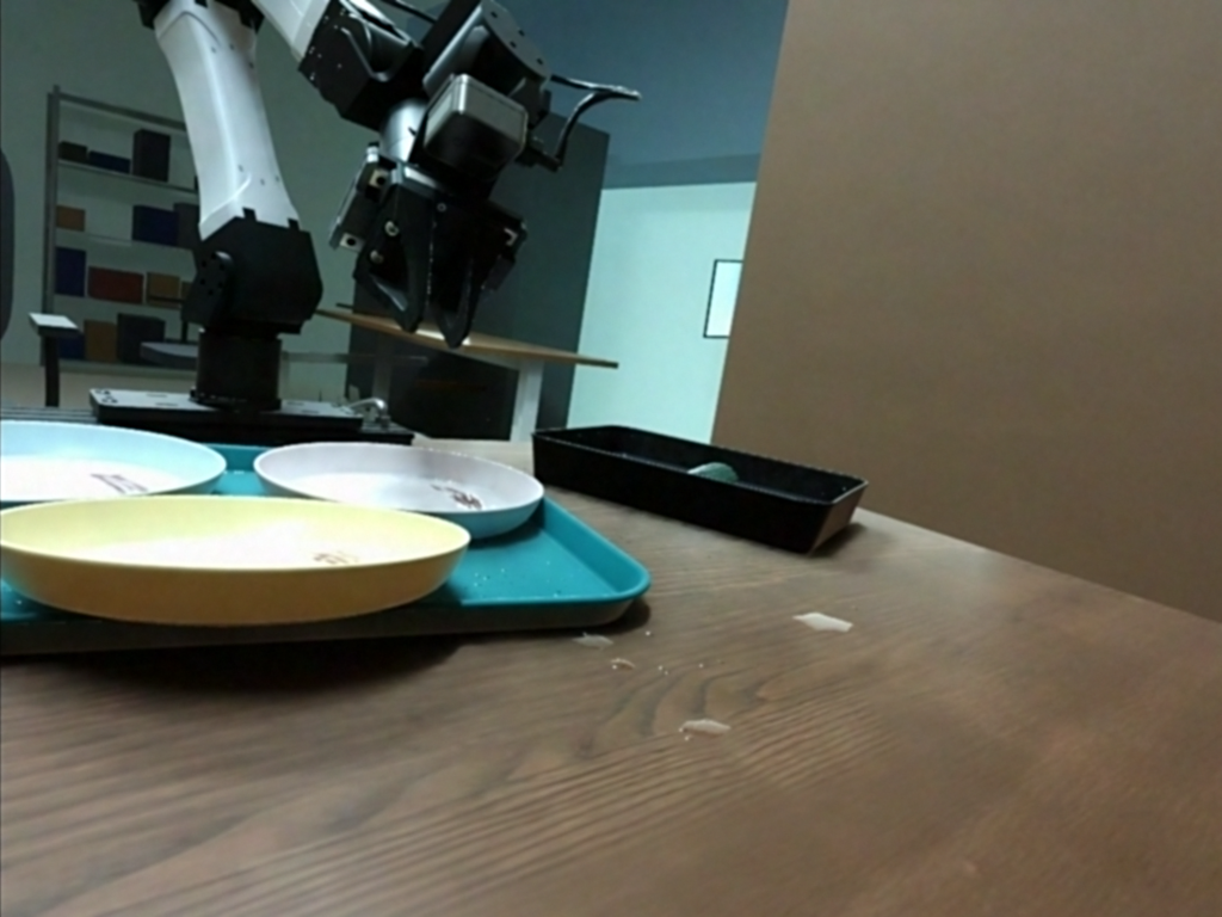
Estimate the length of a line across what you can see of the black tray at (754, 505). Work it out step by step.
Real span ≈ 27.3 cm
Edge pixels: (532, 449), (850, 520)
Span in the image = √((850 − 532)² + (520 − 449)²) = 326 px
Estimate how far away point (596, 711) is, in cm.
29.2
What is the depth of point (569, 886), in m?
0.200
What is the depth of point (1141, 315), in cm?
60.6
